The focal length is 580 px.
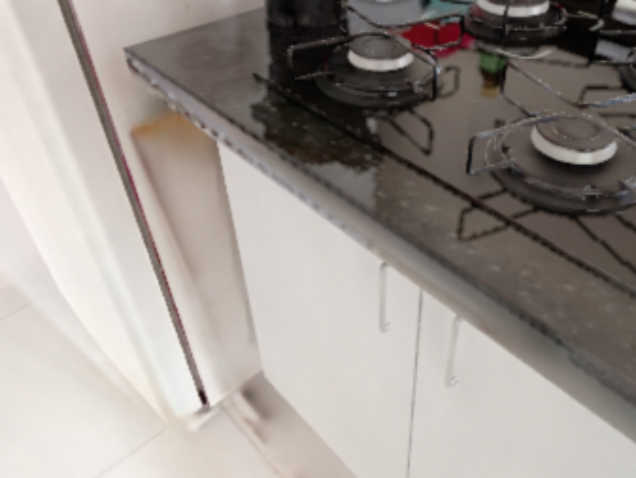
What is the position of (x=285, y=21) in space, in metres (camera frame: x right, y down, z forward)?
(-0.040, -0.286, 0.755)

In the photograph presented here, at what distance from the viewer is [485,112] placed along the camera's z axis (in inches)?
22.24

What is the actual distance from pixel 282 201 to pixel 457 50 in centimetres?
30.1

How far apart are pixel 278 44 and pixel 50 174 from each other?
1.378 feet

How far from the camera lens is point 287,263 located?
2.874 ft

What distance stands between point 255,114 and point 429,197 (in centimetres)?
21.7

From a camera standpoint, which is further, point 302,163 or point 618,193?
point 302,163

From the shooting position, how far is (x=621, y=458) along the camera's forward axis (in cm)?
48.6

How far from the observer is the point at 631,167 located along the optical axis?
45.6cm

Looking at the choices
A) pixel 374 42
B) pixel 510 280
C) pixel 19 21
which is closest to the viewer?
pixel 510 280

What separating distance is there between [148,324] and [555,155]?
85.1 centimetres

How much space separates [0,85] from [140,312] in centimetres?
43.6

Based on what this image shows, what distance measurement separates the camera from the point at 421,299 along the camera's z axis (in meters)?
0.634

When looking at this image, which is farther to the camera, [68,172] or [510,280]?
[68,172]

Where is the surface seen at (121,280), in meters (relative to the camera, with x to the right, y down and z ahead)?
(-0.327, 0.068, 1.019)

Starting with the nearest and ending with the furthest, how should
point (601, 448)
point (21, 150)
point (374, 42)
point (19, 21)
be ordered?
point (601, 448), point (374, 42), point (19, 21), point (21, 150)

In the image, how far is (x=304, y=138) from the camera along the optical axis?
1.818 feet

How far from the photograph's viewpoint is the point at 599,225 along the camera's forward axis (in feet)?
1.404

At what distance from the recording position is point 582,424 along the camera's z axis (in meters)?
0.507

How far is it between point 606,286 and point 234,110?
395 millimetres

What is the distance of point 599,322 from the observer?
365 millimetres

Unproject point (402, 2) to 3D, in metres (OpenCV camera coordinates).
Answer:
(0.125, -0.345, 0.819)
